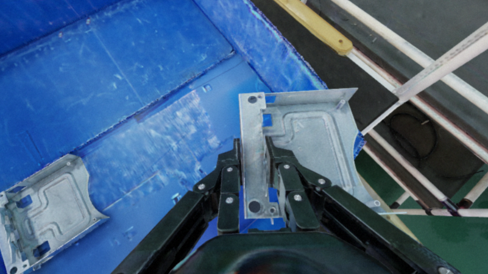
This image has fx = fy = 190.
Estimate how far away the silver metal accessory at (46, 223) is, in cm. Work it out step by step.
Physical size ≈ 11.4 cm
Endpoints: (22, 180), (62, 250)
Size in pixels = √((62 − 22)² + (250 − 180)²) = 81 px
Depth = focal length × physical size ÷ size in pixels = 190 × 11.4 ÷ 81 = 26.7 cm
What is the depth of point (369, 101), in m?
0.349
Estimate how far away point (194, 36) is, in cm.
36.1
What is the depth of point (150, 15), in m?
0.368
